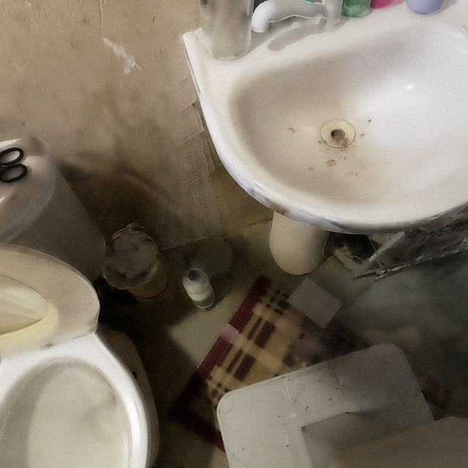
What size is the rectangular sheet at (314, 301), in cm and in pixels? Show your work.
True size ≈ 14.9 cm
Edges: (296, 288), (333, 316)
Apparent size = sqrt((333 - 296)^2 + (316 - 288)^2) = 46 px
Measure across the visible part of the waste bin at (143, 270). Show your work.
True size ≈ 16.9 cm
Edges: (128, 288), (145, 234)
Apparent size = sqrt((145 - 128)^2 + (288 - 234)^2) = 57 px
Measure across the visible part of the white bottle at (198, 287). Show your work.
True size ≈ 7.3 cm
Edges: (187, 293), (210, 283)
Apparent size = sqrt((210 - 187)^2 + (293 - 283)^2) = 25 px
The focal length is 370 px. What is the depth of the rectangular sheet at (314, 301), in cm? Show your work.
Depth = focal length * true size / apparent size = 370 * 14.9 / 46 = 119.8 cm
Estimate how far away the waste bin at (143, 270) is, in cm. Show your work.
Depth = focal length * true size / apparent size = 370 * 16.9 / 57 = 109.7 cm
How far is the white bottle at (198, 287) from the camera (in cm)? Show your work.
Depth = focal length * true size / apparent size = 370 * 7.3 / 25 = 108.0 cm
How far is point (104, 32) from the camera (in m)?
0.563
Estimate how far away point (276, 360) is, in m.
1.196
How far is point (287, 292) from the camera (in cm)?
127.8
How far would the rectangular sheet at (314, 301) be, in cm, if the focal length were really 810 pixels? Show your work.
Depth = focal length * true size / apparent size = 810 * 14.9 / 46 = 262.4 cm
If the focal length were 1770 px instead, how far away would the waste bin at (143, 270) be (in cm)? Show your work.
Depth = focal length * true size / apparent size = 1770 * 16.9 / 57 = 524.8 cm
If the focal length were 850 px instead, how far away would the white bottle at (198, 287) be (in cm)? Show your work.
Depth = focal length * true size / apparent size = 850 * 7.3 / 25 = 248.2 cm
